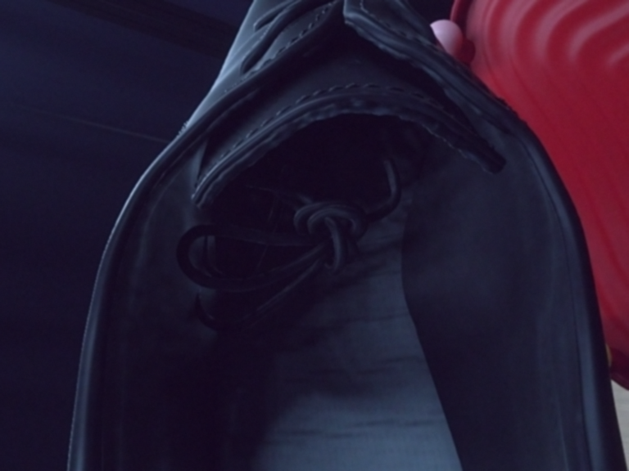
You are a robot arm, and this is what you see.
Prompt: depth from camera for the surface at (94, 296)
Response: 7.7 centimetres

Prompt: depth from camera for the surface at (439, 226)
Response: 14.1 centimetres

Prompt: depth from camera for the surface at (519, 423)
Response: 9.3 centimetres

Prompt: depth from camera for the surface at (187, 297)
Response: 12.3 centimetres

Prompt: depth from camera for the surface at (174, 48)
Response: 160.8 centimetres

